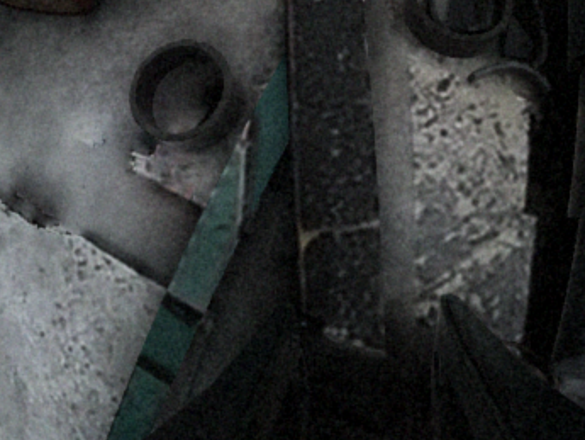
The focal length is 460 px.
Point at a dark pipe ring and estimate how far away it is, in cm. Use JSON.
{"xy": [153, 63], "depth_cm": 10.6}
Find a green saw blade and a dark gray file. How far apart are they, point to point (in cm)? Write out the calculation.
Green saw blade: at (167, 349), depth ≈ 10.9 cm
Dark gray file: at (324, 112), depth ≈ 10.4 cm
Gap in the image plane ≈ 7.0 cm
Depth gap = 10.9 − 10.4 = 0.5 cm
Straight-line distance = √(gap in the image plane² + depth gap²) = √(7.0² + 0.5²) = 7.0 cm
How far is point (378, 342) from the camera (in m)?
0.103
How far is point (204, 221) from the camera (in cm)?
10.9
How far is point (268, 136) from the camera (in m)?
0.109
